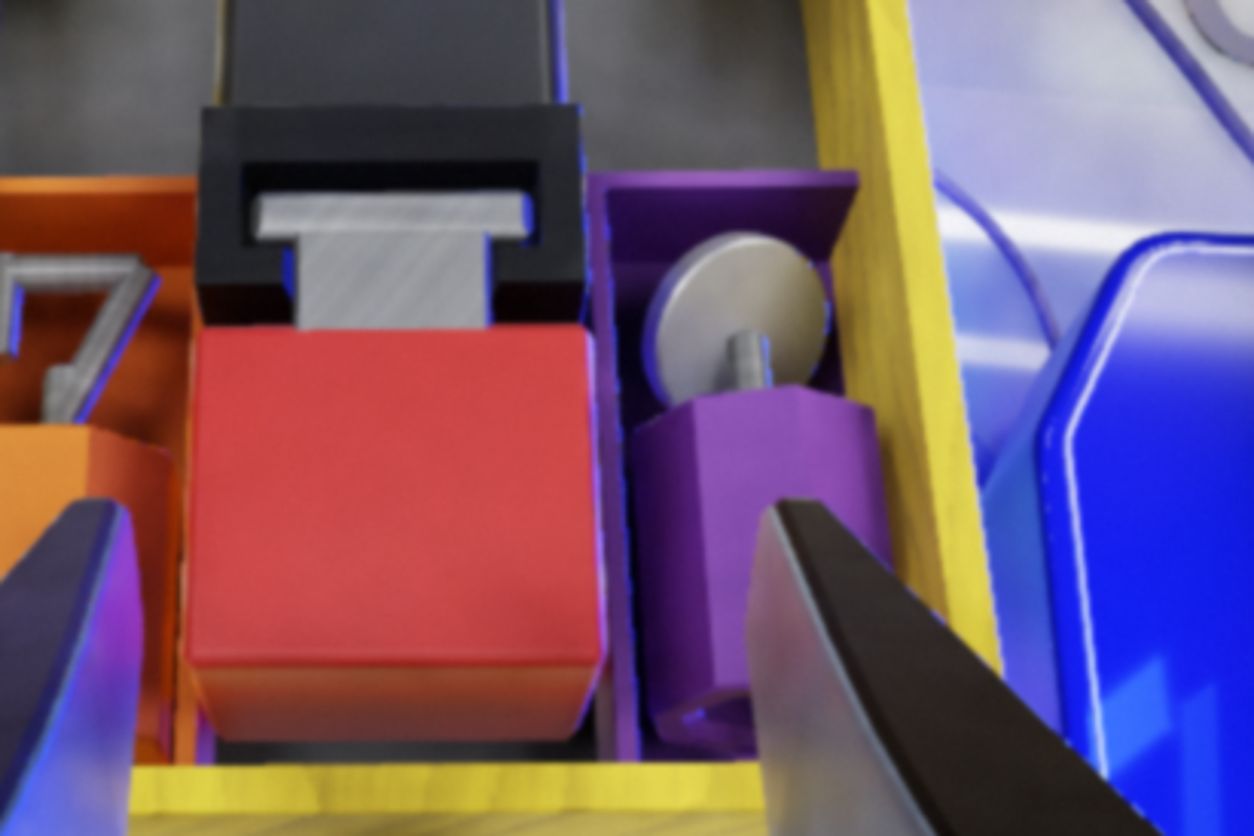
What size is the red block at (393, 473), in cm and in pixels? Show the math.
Actual size: about 3.7 cm
Endpoints: (393, 192), (393, 741)
Size in the image = 741 - 192 = 549 px
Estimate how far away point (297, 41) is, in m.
0.137
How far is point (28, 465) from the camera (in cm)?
13.2
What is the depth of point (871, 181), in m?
0.143
